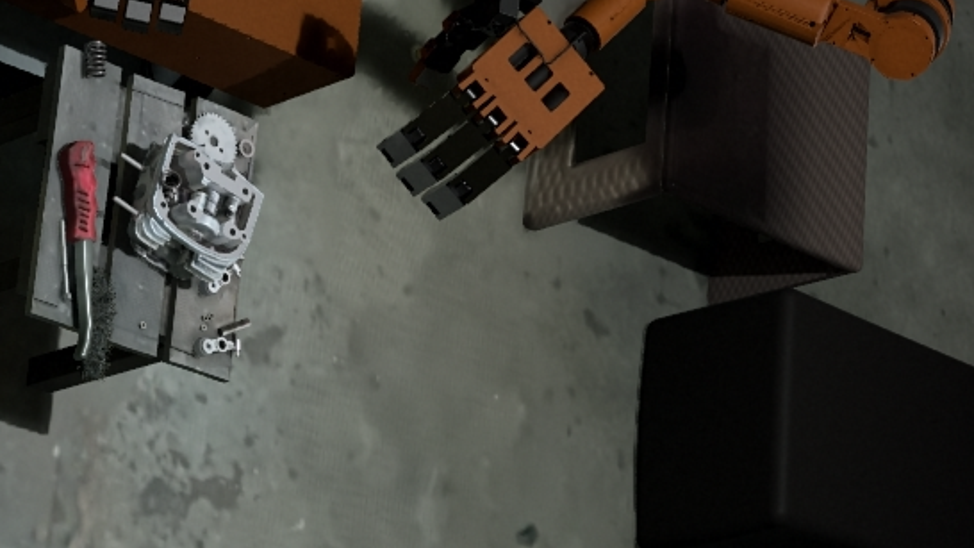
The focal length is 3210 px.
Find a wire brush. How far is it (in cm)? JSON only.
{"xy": [95, 320], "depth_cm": 338.3}
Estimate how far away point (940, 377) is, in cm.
446.3
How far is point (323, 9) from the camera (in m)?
3.750
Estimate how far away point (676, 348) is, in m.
4.400
